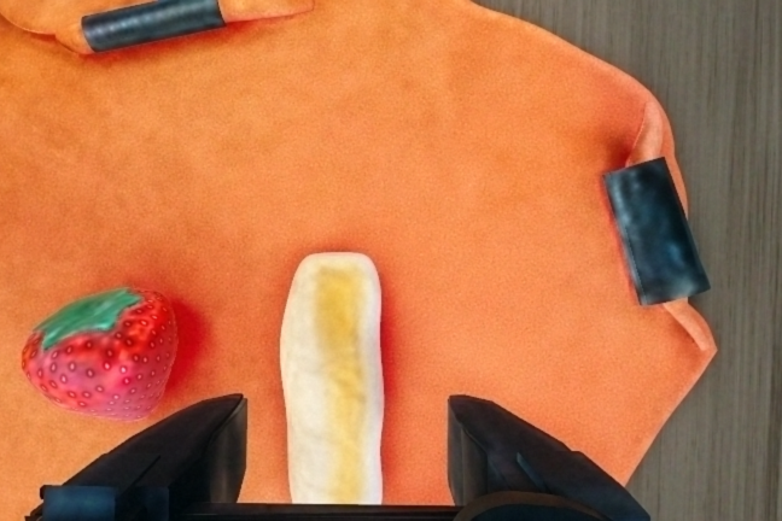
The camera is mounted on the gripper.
Where does the elongated cream-colored food at <332, 374> sit laterally compared with the fingertips? In inches, please.
Answer:
Estimate: 0.2 inches left.
Where does the point at <477, 105> sit, left or right, with respect to the gripper?
Answer:
From what I can see, right.
what correction lines the end effector up with the point at <321, 356>? horizontal and vertical
In inches, please.
Answer:
Approximately 0.3 inches left and 0.6 inches up.
Do we move right or left to line up with the point at <431, 431>?
Answer:
Going by the photo, right.
How far does the hand need to go straight ahead to be even with the elongated cream-colored food at <332, 374>? In inches, please.
Answer:
Roughly 0.6 inches ahead of the tips.
I'm the arm. In my wrist camera, how far is the elongated cream-colored food at <332, 374> above or below where I'm pointing? In inches, please.
Answer:
I'd say 0.4 inches up.
tcp to the point at <321, 356> along the approach axis, how far
In inches, please.
Answer:
About 0.6 inches.
